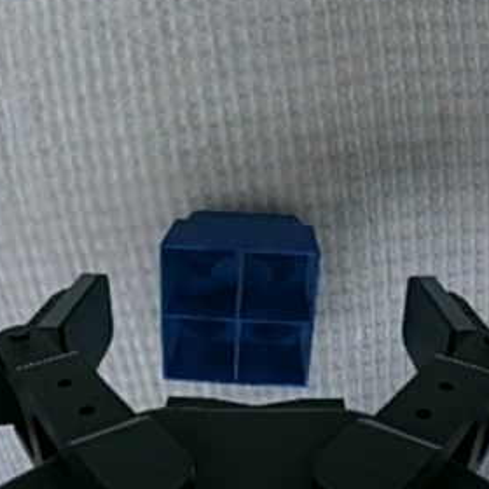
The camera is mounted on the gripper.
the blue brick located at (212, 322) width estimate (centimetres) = 6.3
